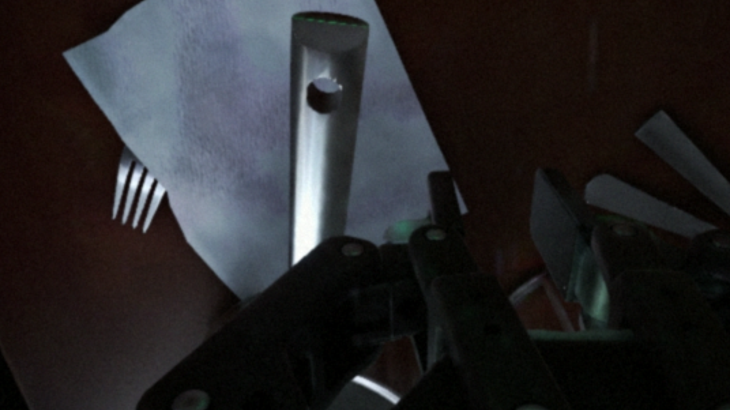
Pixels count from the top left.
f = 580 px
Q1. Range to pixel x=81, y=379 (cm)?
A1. 37.1 centimetres

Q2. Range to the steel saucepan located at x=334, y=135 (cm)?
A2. 18.7 centimetres

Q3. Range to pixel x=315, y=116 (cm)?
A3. 18.2 centimetres

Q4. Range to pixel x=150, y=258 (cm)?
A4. 33.1 centimetres

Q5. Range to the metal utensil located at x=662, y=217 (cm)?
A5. 30.6 centimetres

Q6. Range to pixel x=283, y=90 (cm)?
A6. 28.2 centimetres

